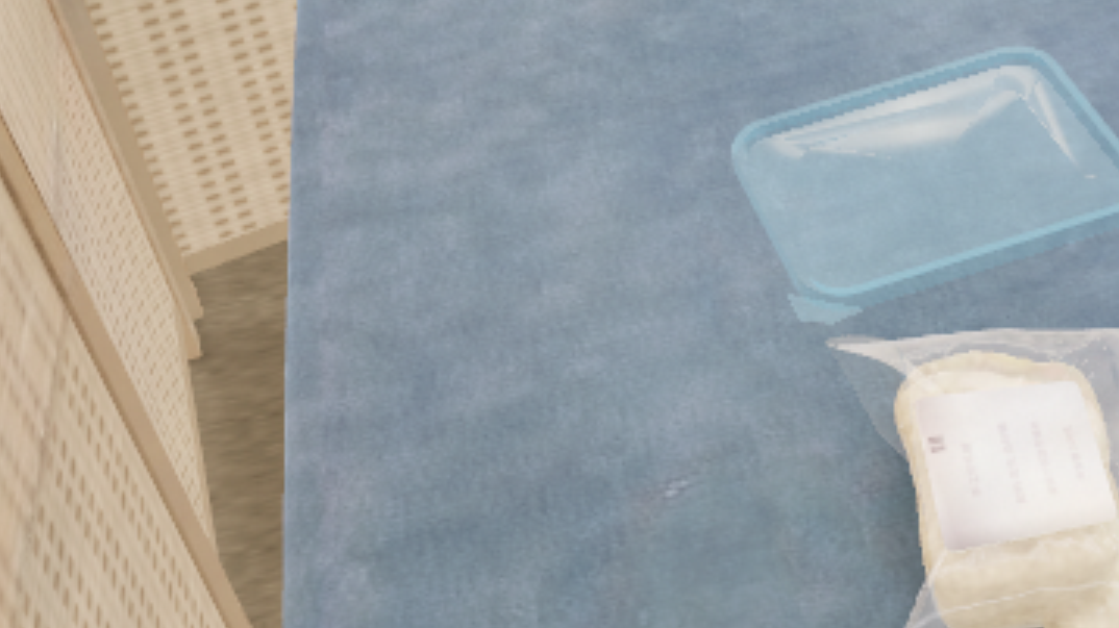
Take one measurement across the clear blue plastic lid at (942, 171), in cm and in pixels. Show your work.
Physical size: about 14.3 cm
Opposite edges: (765, 232), (1102, 118)
Size in the image = sqrt((1102 - 765)^2 + (232 - 118)^2) = 356 px
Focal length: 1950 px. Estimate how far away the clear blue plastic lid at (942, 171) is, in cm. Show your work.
Depth = focal length * physical size / size in the image = 1950 * 14.3 / 356 = 78.3 cm
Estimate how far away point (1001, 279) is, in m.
0.722
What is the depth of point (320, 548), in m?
0.655
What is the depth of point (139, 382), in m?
1.449
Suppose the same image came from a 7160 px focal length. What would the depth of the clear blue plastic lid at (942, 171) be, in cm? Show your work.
Depth = focal length * physical size / size in the image = 7160 * 14.3 / 356 = 287.6 cm
